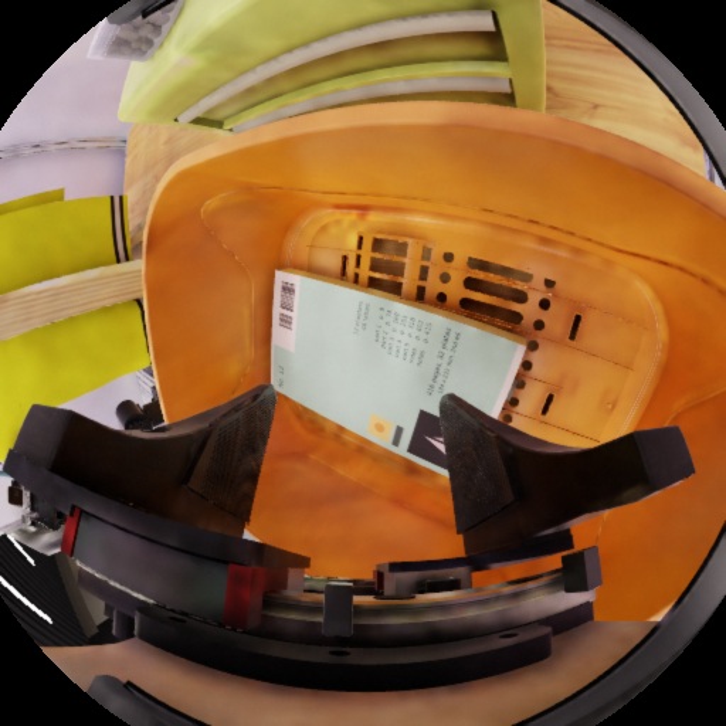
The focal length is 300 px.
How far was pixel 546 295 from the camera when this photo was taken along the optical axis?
0.176 metres

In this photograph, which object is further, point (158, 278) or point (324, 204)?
point (324, 204)

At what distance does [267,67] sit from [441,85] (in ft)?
0.343

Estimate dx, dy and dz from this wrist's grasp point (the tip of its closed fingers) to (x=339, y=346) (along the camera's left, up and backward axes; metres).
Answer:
(0.018, 0.026, -0.111)

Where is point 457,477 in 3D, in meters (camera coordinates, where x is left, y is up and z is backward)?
(-0.041, -0.050, -0.119)

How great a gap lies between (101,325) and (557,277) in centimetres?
47.3

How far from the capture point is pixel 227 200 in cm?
18.1

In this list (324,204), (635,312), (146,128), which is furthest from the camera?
(146,128)

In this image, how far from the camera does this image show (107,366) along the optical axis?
28.9 centimetres

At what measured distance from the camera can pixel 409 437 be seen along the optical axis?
246mm

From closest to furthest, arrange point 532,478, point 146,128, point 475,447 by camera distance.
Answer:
point 532,478, point 475,447, point 146,128

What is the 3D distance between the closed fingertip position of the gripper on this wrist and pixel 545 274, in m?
0.150

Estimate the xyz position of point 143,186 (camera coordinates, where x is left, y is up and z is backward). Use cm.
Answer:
(50.7, 40.8, -46.8)

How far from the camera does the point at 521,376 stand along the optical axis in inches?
7.98

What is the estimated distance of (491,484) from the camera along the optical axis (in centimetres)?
8.7

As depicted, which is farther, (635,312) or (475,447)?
(635,312)

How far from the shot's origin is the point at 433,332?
0.678 ft

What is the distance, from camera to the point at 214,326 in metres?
0.244

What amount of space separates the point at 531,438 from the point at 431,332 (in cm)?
13.2

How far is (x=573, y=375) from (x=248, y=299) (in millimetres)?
286

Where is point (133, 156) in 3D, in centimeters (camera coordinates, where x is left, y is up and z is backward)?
(59.9, 54.0, -47.6)

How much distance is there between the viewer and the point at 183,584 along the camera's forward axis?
0.074 ft

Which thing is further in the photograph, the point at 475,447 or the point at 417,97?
the point at 417,97

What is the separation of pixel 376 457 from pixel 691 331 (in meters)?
0.295

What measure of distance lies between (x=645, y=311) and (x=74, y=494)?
26.8 centimetres

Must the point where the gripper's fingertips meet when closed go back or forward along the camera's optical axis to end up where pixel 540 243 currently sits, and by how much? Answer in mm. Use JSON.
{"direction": "forward", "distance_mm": 22}

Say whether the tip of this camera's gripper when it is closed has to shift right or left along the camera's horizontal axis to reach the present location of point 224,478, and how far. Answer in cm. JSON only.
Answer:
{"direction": "left", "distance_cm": 4.6}
